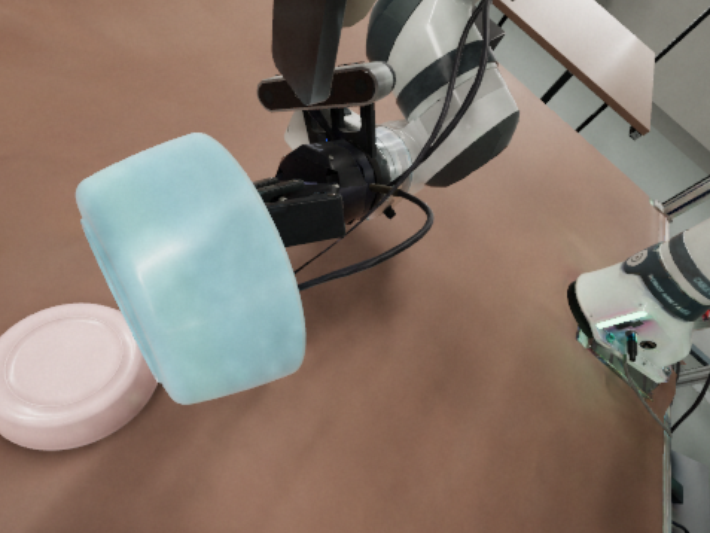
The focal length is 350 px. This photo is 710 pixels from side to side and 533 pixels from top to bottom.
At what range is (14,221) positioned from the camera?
0.365 m

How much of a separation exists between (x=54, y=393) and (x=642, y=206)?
1323mm

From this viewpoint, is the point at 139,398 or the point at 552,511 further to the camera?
the point at 552,511

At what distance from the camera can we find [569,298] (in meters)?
0.633

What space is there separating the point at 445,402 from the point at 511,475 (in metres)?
0.117

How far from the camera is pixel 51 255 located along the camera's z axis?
1.186ft

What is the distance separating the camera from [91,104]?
461 millimetres

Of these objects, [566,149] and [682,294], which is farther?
[566,149]

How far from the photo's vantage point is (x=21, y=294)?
1.107 ft

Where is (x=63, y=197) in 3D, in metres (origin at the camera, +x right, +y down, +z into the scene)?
(-0.306, -0.074, 0.393)

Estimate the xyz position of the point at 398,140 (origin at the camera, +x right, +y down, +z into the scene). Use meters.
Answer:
(0.043, -0.121, 0.336)

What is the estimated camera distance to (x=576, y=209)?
822 mm

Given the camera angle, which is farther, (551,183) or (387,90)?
(551,183)

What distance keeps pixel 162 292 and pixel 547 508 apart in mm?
516

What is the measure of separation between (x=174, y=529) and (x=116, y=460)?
0.073 metres

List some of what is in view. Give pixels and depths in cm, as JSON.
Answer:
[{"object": "blue bowl", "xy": [244, 311], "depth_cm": 12.1}, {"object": "pink bowl", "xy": [90, 366], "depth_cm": 28.8}]

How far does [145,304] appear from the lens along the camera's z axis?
0.365ft

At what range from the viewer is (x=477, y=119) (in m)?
0.305
